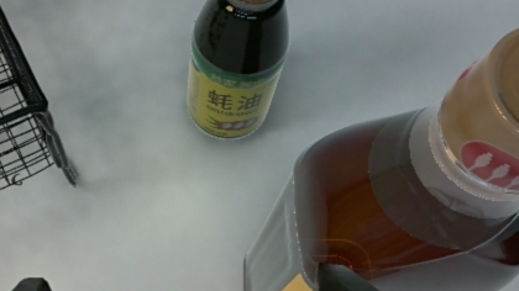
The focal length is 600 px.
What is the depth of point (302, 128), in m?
0.412
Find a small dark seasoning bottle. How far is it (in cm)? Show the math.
Position in the image: (239, 91)
Endpoints: (190, 50), (281, 68)
Size in pixels = sqrt((281 - 190)^2 + (68 - 50)^2) = 93 px
Actual size ≈ 5.2 cm
Distance = focal length * actual size / size in pixels = 600 * 5.2 / 93 = 33.5 cm
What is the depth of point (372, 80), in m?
0.427
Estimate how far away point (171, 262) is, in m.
0.377
